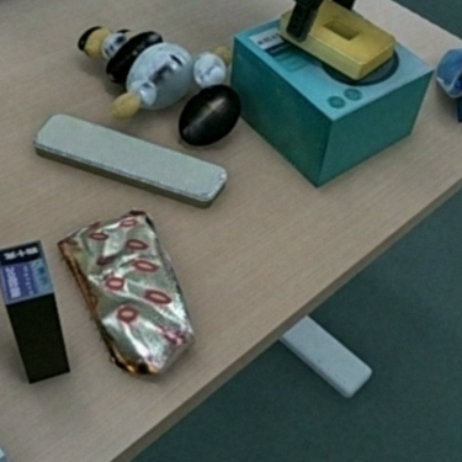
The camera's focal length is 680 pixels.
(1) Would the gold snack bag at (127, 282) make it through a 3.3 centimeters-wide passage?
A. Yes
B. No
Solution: B
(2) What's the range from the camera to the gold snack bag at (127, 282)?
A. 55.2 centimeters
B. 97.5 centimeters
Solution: A
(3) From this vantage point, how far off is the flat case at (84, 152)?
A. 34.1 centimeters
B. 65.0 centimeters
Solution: B
